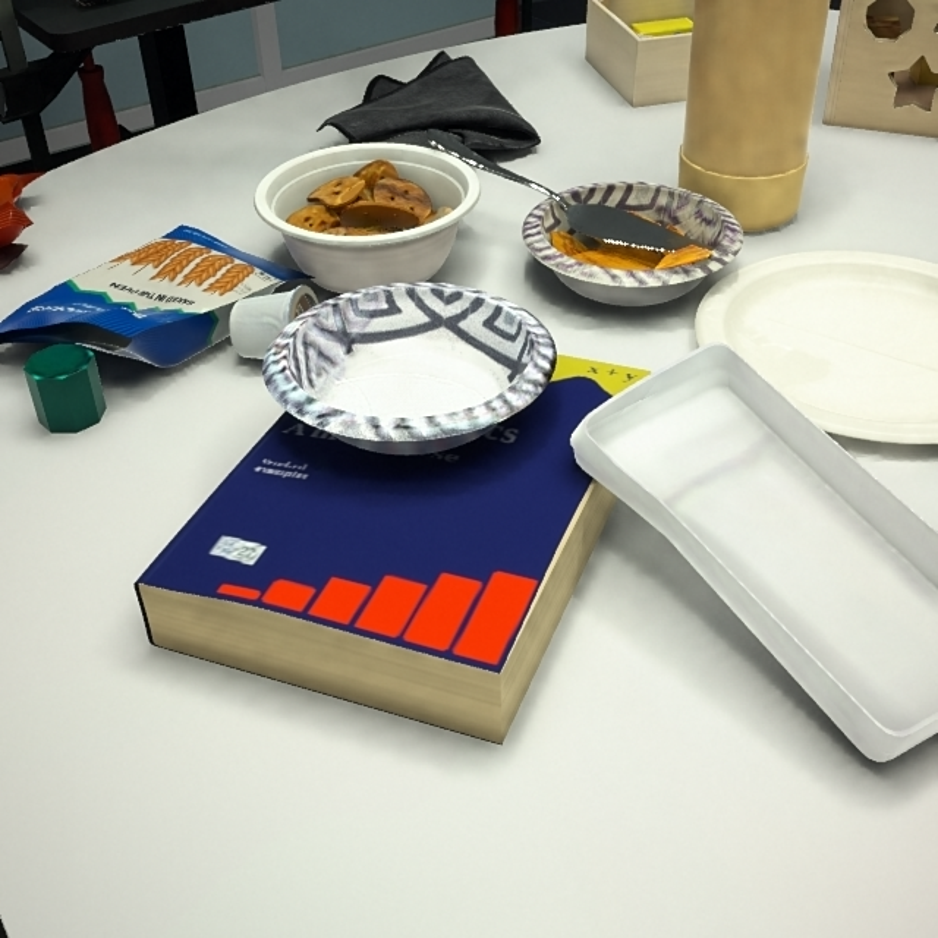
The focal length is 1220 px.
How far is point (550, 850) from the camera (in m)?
0.494
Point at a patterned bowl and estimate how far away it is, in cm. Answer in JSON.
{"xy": [431, 370], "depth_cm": 68.5}
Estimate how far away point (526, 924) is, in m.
0.469
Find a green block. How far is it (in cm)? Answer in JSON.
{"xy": [69, 368], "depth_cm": 71.2}
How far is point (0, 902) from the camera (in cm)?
48.2
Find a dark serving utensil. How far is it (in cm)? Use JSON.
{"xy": [600, 222], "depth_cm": 86.1}
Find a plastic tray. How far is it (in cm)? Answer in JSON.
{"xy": [730, 516], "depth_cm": 60.1}
